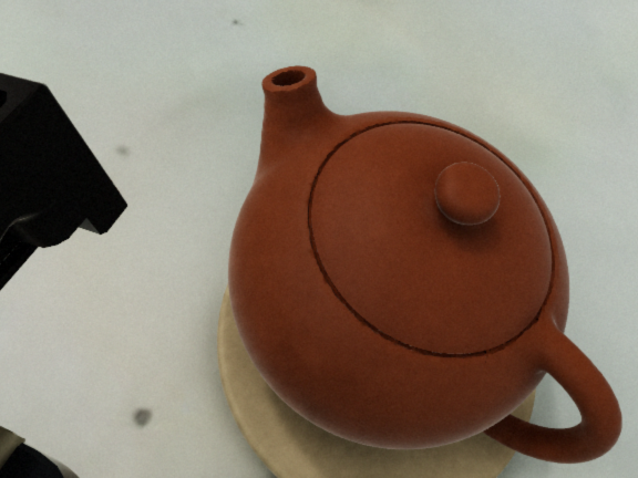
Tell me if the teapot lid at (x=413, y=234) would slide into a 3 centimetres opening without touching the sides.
no
